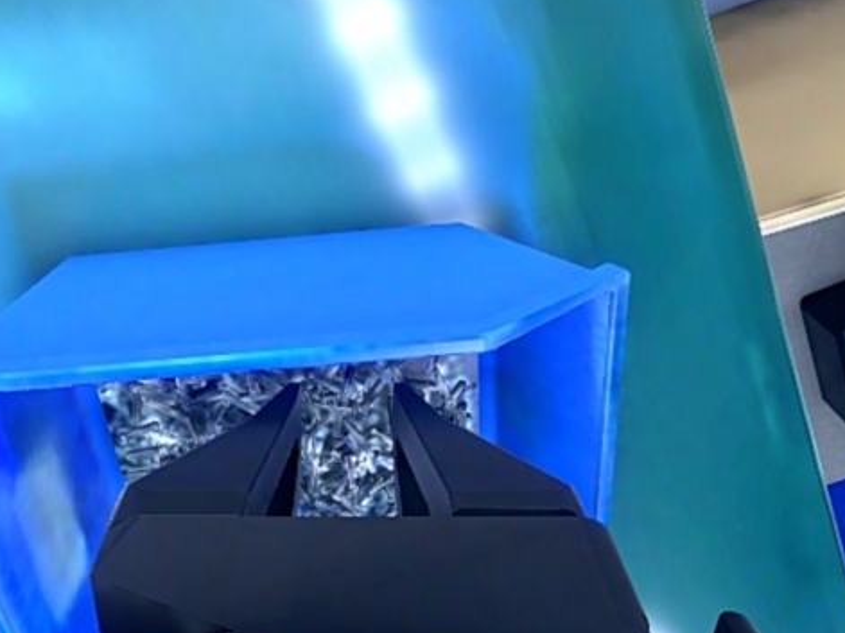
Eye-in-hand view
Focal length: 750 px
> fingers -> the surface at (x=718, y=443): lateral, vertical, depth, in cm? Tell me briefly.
Estimate: 10.9 cm to the right, 3.1 cm down and 2.3 cm forward.
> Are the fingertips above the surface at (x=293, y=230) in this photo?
No.
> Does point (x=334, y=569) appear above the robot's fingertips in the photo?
No.
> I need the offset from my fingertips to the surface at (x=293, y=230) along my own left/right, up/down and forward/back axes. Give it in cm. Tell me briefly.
It's 1.3 cm to the left, 3.6 cm up and 2.3 cm forward.
